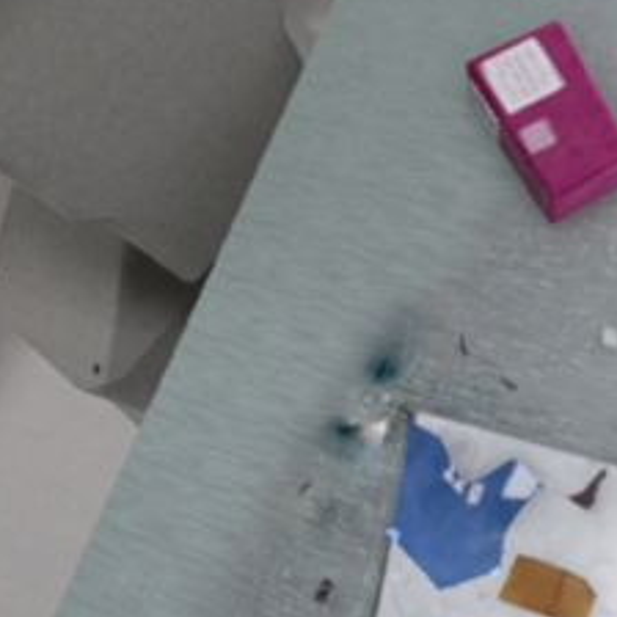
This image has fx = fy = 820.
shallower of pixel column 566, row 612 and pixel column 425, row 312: Pixel column 566, row 612.
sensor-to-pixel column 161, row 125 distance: 48.5 centimetres.
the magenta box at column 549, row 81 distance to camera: 40.9 centimetres.
